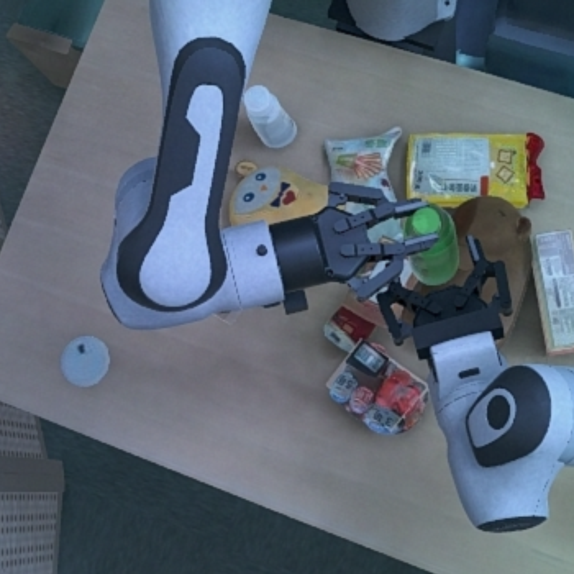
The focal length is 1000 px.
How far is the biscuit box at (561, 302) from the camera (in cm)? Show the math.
True span ≈ 16.3 cm
Endpoints: (549, 231), (570, 352)
Span in pixels = √((570 - 549)² + (352 - 231)²) = 123 px
Distance from the camera = focal length × true span / span in pixels = 1000 × 16.3 / 123 = 132.5 cm
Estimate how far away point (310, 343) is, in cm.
141.8
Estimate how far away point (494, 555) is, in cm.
133.2
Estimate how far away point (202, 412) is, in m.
1.419
